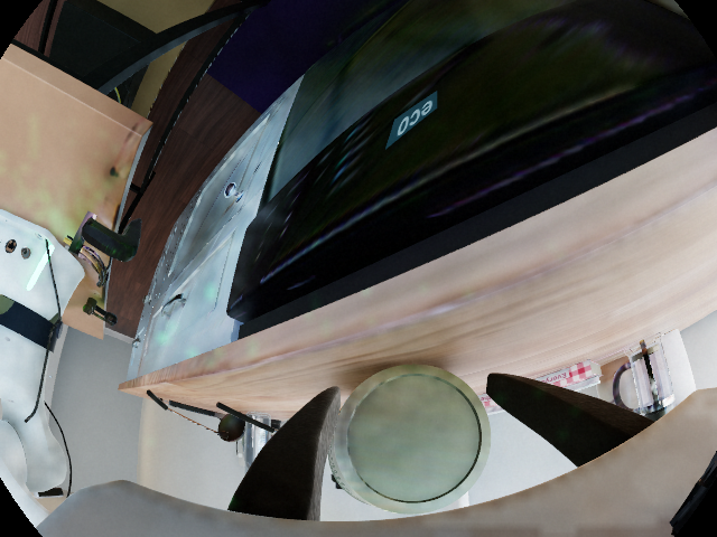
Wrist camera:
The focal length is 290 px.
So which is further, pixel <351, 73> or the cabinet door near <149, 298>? cabinet door near <149, 298>
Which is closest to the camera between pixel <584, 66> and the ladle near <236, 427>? pixel <584, 66>
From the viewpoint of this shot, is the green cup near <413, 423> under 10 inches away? Yes.
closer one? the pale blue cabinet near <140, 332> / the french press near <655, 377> french press
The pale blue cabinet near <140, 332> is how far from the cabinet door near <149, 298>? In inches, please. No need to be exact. 6
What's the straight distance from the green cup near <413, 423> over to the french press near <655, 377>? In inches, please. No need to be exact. 16
